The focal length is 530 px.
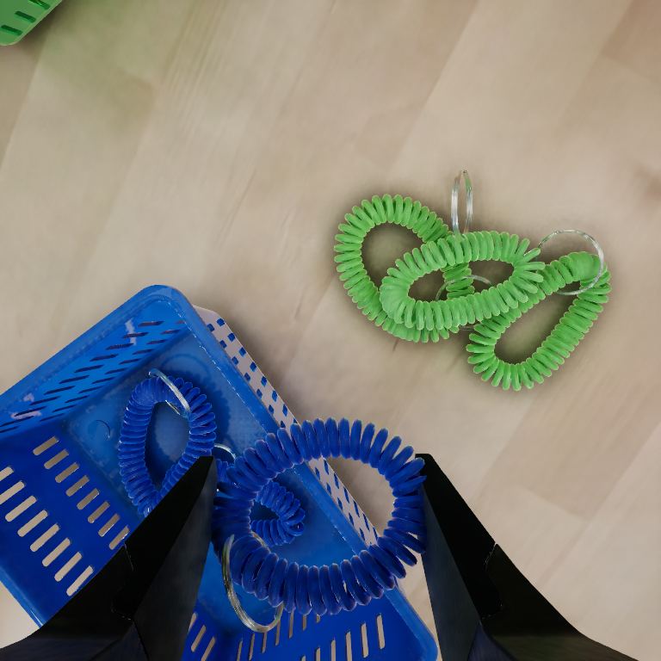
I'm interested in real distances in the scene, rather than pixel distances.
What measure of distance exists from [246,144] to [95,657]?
175 millimetres

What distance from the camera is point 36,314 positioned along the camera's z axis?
22.8cm

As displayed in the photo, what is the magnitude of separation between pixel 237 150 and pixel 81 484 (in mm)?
164

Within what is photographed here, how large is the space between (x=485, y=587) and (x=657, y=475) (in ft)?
0.519

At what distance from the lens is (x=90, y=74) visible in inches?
8.13

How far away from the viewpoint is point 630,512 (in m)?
0.222

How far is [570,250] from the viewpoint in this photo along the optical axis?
20.4 centimetres

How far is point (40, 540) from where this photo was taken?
249 mm

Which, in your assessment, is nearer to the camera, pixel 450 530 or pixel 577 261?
pixel 450 530

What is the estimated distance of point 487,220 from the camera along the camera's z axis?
204 mm

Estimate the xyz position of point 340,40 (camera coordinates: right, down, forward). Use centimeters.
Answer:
(0.4, -10.7, 19.7)

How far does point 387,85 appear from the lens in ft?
0.650

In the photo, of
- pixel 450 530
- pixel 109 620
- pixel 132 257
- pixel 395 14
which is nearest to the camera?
pixel 109 620

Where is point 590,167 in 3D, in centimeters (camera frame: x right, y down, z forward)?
(9.7, -6.1, 19.8)

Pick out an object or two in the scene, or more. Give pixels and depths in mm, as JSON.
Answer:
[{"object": "blue ring", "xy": [240, 550], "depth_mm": 129}, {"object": "green ring", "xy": [395, 283], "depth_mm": 195}]

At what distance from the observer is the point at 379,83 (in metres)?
0.198

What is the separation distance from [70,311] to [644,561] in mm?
266

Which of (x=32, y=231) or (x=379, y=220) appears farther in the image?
(x=32, y=231)
